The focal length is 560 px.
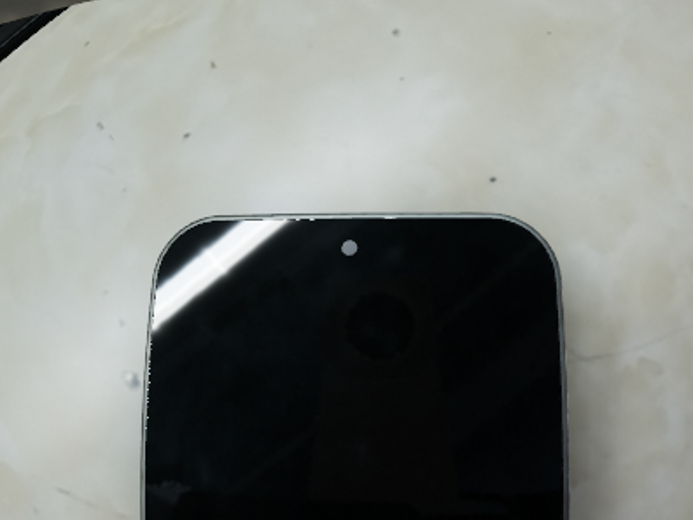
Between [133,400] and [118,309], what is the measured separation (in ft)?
0.07

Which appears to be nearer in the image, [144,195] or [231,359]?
[231,359]

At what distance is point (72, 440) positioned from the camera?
0.375 feet

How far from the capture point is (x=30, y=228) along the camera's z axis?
5.18 inches

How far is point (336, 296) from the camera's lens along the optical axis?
9.1 centimetres

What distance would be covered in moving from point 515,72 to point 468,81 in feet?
0.04

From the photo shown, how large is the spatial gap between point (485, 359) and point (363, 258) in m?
0.03

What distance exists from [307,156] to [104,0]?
0.305 feet

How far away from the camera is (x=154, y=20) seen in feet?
0.48

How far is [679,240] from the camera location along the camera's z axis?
0.11 meters

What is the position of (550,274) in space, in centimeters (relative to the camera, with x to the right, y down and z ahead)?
(3.4, 0.2, 8.8)

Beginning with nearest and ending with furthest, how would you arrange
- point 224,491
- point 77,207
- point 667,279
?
point 224,491
point 667,279
point 77,207

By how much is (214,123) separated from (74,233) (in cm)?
4.5

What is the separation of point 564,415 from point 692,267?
0.06m

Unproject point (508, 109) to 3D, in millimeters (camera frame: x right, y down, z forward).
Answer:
(38, -37, 127)

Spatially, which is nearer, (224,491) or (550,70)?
(224,491)

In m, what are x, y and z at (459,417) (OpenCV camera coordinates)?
(0.017, 0.025, 0.083)

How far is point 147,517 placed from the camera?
3.31 inches

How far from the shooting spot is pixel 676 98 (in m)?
0.12

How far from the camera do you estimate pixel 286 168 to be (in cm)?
12.8

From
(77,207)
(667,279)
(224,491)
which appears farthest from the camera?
(77,207)

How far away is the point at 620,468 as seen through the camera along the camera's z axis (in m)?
0.10
